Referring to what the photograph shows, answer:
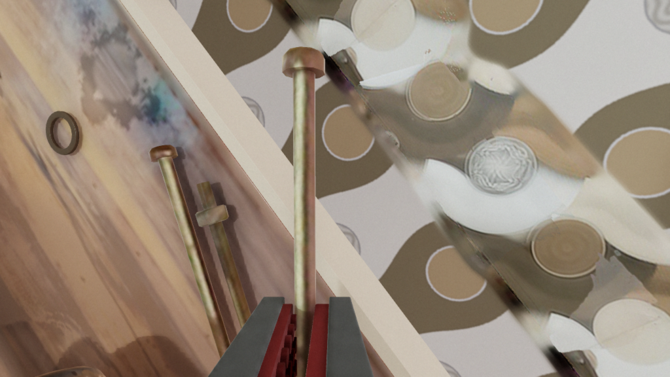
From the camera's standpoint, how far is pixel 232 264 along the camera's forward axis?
0.345 ft

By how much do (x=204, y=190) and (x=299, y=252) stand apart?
5.6cm

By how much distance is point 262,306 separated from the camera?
2.47 inches

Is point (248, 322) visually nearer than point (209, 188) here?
Yes

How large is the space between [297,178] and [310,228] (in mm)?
11

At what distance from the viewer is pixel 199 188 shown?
10.3 cm

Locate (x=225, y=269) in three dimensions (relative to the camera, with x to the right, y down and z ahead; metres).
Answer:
(-0.037, 0.027, 0.104)

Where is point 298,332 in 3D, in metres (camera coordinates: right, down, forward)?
(-0.008, 0.030, 0.065)

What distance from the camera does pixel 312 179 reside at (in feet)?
0.206

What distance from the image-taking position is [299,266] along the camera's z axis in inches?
2.50

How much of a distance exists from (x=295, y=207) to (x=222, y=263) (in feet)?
0.182

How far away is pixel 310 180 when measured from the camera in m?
0.063

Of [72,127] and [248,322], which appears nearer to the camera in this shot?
[248,322]

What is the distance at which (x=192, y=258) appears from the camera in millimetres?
108

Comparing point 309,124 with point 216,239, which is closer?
point 309,124

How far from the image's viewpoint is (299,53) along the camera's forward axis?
0.058 m

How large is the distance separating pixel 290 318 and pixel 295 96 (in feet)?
0.149
